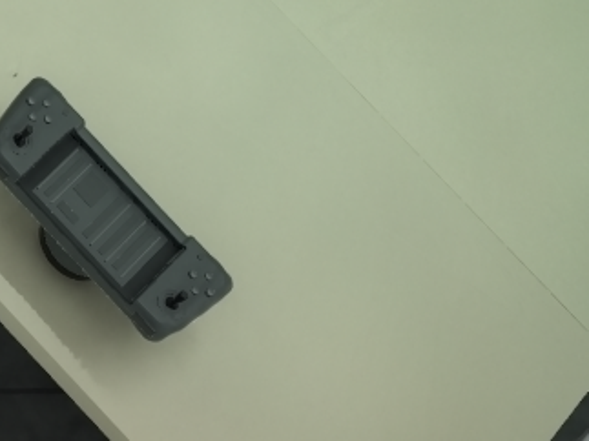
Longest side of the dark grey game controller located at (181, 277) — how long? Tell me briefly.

close to 0.21 m

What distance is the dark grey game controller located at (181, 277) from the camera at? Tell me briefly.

It's 2.53 m away.

